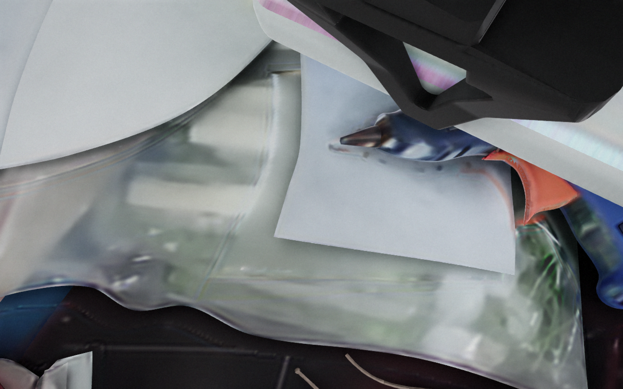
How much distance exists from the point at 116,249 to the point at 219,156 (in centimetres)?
7.3

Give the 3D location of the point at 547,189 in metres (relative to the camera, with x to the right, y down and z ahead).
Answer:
(0.102, -0.002, 0.187)

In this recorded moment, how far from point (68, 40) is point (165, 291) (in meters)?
0.161

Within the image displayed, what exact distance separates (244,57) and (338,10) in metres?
0.171

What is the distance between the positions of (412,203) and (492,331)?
0.065 meters

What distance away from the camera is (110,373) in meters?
0.224

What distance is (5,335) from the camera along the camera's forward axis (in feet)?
0.802

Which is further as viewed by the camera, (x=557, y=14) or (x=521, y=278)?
(x=521, y=278)

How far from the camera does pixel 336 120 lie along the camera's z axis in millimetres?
208

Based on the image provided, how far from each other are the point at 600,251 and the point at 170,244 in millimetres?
201

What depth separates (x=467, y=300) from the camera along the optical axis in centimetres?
19.0

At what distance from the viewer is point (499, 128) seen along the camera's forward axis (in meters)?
0.126

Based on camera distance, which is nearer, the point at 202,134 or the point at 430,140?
the point at 430,140

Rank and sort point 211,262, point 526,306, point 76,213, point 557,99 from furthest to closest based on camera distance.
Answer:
1. point 76,213
2. point 211,262
3. point 526,306
4. point 557,99

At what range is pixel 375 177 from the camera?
201 millimetres

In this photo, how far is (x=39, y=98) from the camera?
239mm

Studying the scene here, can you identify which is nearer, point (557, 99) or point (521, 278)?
point (557, 99)

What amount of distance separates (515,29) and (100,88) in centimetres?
22.7

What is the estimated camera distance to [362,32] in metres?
0.101

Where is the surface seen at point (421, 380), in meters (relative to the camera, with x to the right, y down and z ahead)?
(0.051, 0.086, 0.199)

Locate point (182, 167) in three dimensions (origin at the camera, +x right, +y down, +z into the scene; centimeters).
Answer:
(-7.0, -1.5, 23.5)

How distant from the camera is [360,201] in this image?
0.193 metres

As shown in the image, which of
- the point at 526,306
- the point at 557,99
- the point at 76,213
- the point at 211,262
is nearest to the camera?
the point at 557,99
